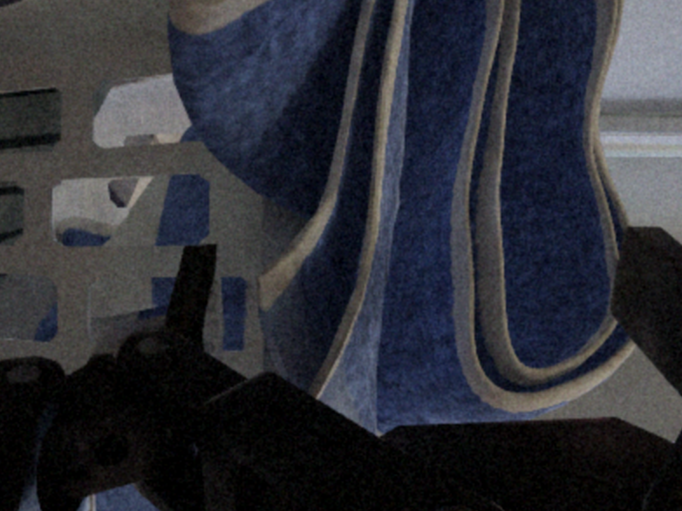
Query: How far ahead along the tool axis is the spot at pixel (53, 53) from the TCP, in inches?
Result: 4.4
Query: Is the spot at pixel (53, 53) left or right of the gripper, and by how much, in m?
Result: left 0.107
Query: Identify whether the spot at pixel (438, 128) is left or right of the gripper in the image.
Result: right
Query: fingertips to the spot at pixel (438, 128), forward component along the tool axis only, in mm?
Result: 82
